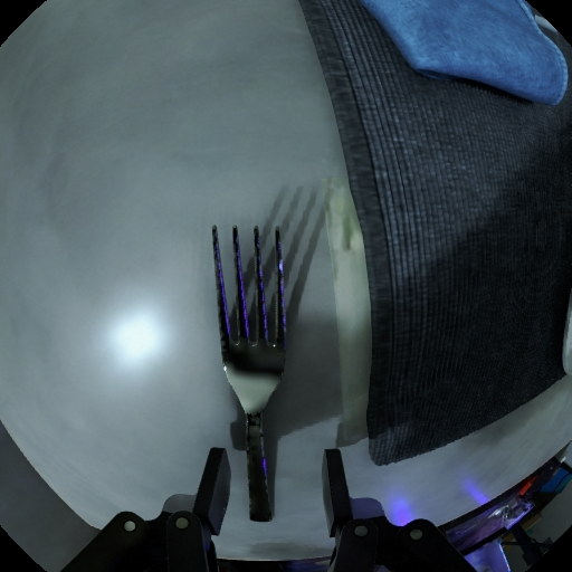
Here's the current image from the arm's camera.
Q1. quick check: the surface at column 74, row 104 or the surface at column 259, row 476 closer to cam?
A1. surface at column 74, row 104

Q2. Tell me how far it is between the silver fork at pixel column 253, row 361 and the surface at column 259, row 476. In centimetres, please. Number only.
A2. 6.9

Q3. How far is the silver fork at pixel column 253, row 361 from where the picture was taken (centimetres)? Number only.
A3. 9.5

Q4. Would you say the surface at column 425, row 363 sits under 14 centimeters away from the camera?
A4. yep

